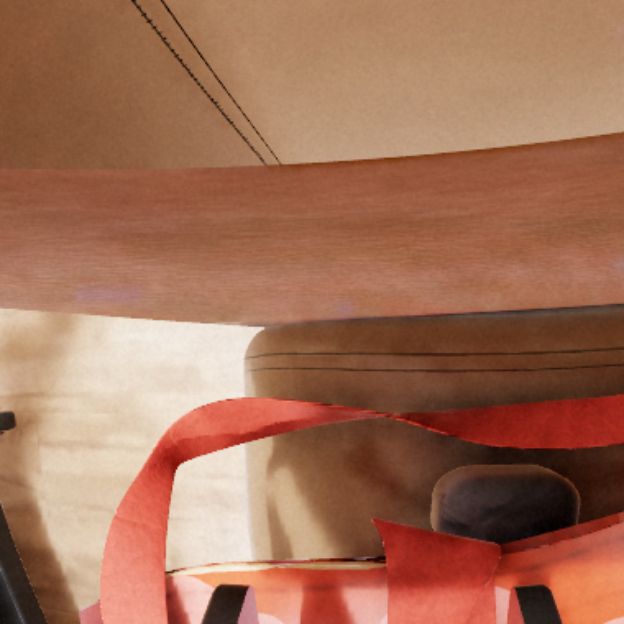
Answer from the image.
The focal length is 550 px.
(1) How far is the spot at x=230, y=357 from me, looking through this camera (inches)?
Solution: 26.2 in, roughly.
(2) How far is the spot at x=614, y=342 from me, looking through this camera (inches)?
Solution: 6.7 in, roughly.
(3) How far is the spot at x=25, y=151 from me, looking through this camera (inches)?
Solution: 4.3 in, roughly.
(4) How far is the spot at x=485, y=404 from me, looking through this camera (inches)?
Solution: 6.8 in, roughly.
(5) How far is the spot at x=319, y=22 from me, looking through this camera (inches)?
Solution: 7.0 in, roughly.
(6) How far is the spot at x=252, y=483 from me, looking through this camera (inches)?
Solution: 9.2 in, roughly.
